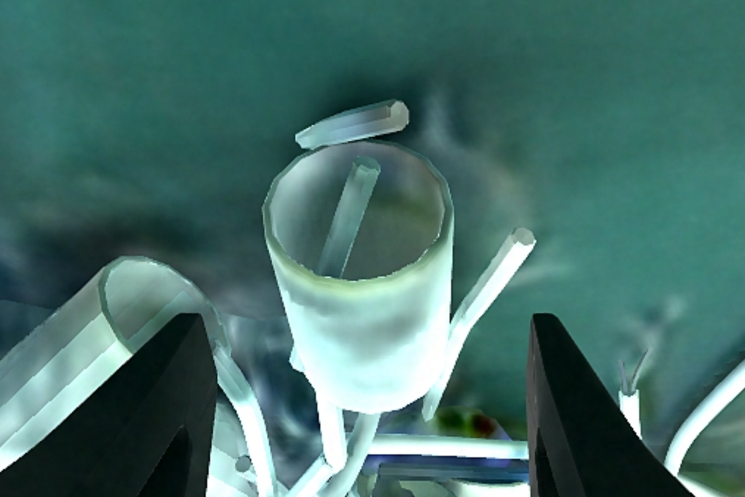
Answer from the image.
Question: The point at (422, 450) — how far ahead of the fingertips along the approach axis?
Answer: approximately 3.0 centimetres

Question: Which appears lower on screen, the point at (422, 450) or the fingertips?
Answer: the point at (422, 450)

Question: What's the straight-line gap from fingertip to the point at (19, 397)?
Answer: approximately 6.7 centimetres

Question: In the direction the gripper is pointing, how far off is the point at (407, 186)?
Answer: approximately 2.7 centimetres

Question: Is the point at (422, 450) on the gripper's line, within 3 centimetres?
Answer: no

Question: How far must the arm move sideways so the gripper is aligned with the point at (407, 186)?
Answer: 0.5 centimetres to the right

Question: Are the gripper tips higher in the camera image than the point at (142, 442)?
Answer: yes

